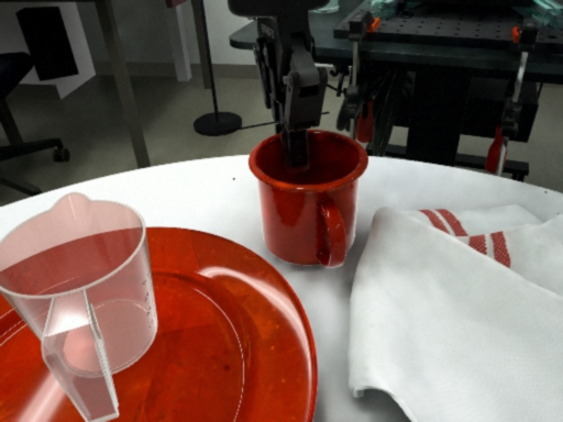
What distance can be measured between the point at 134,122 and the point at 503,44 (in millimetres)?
1509

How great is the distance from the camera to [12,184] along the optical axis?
167.7cm

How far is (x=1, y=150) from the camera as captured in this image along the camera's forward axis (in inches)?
71.59

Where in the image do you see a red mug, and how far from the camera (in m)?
(301, 213), 0.338 m

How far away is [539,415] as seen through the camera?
250 millimetres

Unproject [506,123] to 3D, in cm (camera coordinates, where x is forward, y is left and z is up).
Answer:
(56.5, -27.6, 10.7)

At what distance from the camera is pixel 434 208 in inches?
16.85

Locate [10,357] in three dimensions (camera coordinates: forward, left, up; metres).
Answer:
(0.294, 0.173, -0.094)

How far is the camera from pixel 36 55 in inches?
70.41

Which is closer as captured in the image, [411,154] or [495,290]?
[495,290]

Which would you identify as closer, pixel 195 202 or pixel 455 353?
pixel 455 353

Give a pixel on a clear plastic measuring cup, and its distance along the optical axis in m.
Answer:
(105, 252), 0.307 m

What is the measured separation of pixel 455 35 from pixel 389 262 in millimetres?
405

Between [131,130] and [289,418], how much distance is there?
1766 mm

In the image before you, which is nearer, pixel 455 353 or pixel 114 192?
pixel 455 353

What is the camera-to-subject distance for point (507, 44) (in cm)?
58.0

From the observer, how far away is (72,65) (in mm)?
1760

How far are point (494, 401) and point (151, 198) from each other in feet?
1.125

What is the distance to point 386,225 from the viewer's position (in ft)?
1.157
